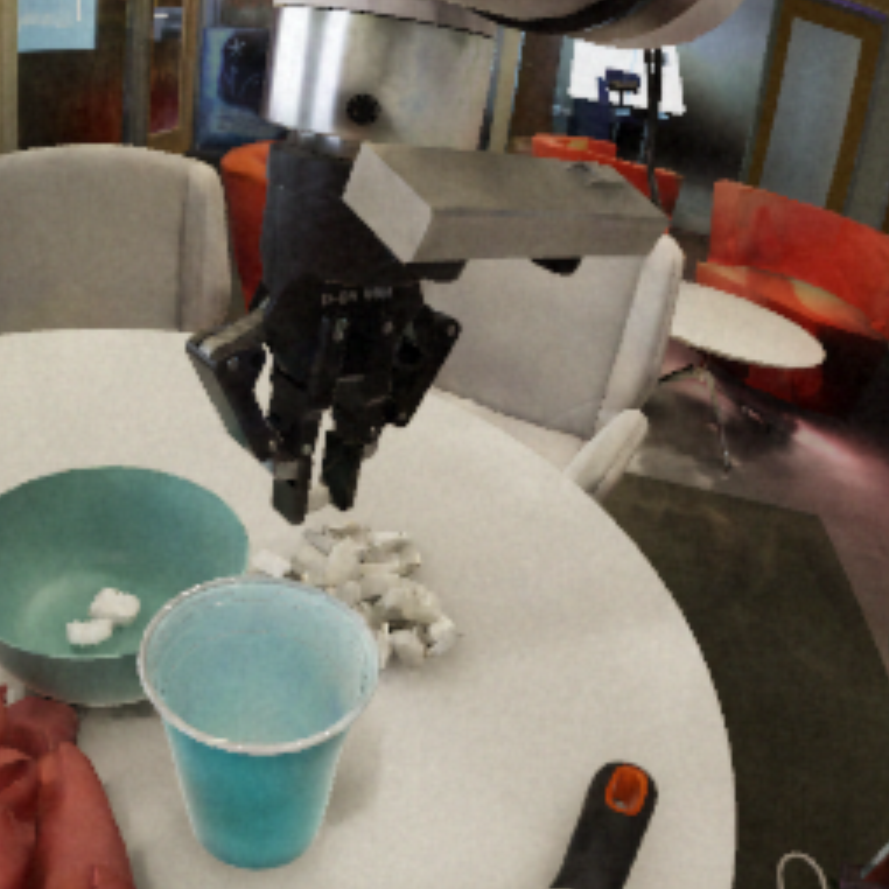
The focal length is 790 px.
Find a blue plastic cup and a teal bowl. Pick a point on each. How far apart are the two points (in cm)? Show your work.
Blue plastic cup: at (260, 757), depth ≈ 26.7 cm
Teal bowl: at (166, 533), depth ≈ 49.8 cm
Offset across the image ≈ 10.7 cm
Depth offset = 49.8 - 26.7 = 23.1 cm
Total distance = √(offset across the image² + depth offset²) = √(10.7² + 23.1²) = 25.5 cm
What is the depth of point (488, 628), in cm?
49.5
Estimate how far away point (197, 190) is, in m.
1.333
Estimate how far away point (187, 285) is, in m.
1.387
